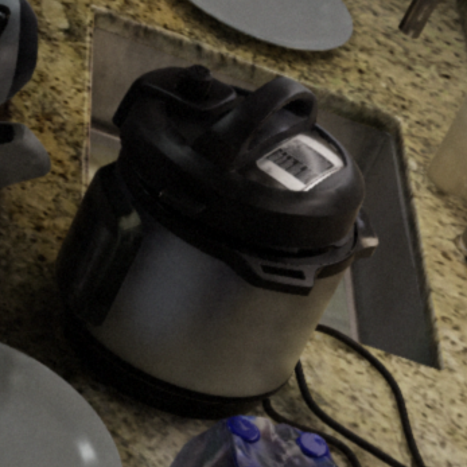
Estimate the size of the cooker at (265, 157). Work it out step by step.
Actual span ~ 23.8 cm
Opposite edges: (111, 119), (364, 182)
Span in the image = sqrt((364 - 111)**2 + (182 - 119)**2) = 261 px
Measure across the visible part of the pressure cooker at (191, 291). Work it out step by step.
Actual span ~ 24.7 cm
Opposite edges: (56, 259), (318, 322)
Span in the image = sqrt((318 - 56)**2 + (322 - 259)**2) = 269 px
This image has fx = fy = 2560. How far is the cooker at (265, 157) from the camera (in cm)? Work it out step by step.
Depth = focal length * actual span / span in the image = 2560 * 23.8 / 261 = 233.4 cm
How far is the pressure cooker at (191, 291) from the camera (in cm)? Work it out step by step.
Depth = focal length * actual span / span in the image = 2560 * 24.7 / 269 = 235.1 cm
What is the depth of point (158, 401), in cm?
233.2
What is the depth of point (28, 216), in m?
2.533
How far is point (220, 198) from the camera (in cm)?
224.2
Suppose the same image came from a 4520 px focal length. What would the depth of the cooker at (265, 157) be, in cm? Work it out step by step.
Depth = focal length * actual span / span in the image = 4520 * 23.8 / 261 = 412.2 cm
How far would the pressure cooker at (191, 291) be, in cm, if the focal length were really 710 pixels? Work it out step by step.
Depth = focal length * actual span / span in the image = 710 * 24.7 / 269 = 65.2 cm
